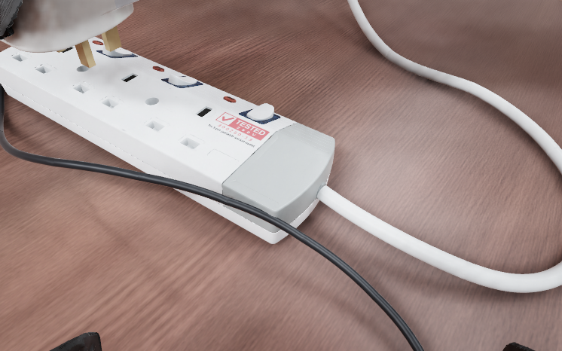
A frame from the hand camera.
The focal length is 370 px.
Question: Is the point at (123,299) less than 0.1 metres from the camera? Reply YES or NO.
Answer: NO

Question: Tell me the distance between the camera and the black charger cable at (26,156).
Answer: Seen from the camera, the black charger cable at (26,156) lies at a depth of 0.16 metres.

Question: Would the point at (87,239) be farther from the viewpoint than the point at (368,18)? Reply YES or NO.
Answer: NO

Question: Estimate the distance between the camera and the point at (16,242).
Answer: Seen from the camera, the point at (16,242) lies at a depth of 0.16 metres.

